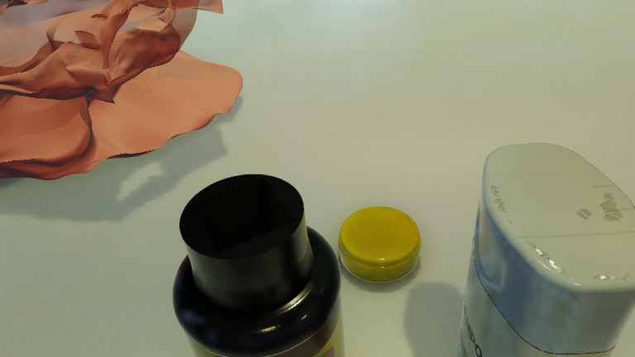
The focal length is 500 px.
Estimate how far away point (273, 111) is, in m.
0.38
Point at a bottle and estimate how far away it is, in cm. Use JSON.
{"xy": [248, 292], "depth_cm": 12.8}
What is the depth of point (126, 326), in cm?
23.5
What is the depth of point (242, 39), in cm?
48.8
